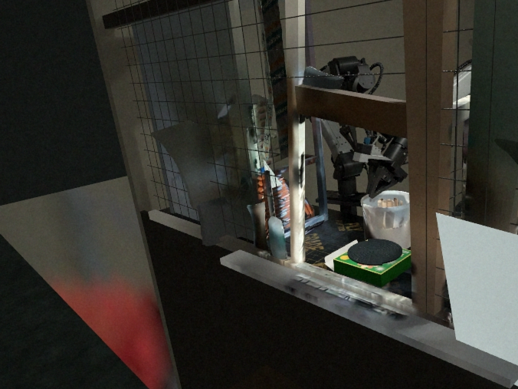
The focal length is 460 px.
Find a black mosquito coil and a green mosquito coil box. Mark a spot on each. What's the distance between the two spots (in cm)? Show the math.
Black mosquito coil: at (378, 256), depth ~ 104.9 cm
Green mosquito coil box: at (338, 264), depth ~ 106.4 cm
Difference in the image plane ~ 9.3 cm
Depth difference = 106.4 - 104.9 = 1.5 cm
Straight-line distance = sqrt(difference in the image plane**2 + depth difference**2) = sqrt(9.3**2 + 1.5**2) = 9.4 cm
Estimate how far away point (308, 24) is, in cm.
119.9
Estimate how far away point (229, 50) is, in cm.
110.8
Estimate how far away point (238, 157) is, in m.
1.22
